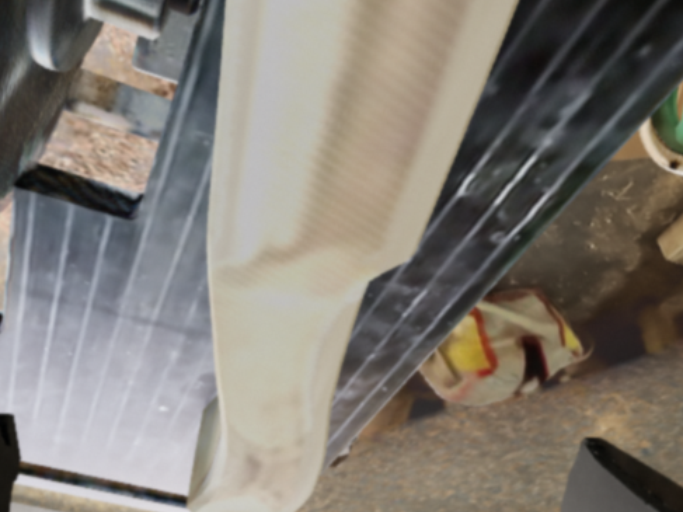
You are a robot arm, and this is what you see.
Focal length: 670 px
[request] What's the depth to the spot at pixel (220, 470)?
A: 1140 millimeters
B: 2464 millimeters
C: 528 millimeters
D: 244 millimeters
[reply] D
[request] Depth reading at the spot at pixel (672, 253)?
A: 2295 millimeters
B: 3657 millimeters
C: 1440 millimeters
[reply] C
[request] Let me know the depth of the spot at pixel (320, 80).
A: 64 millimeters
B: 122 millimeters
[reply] B
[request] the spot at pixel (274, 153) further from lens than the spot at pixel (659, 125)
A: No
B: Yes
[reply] A
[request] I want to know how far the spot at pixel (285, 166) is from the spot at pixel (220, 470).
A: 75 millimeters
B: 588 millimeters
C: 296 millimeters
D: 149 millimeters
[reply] D
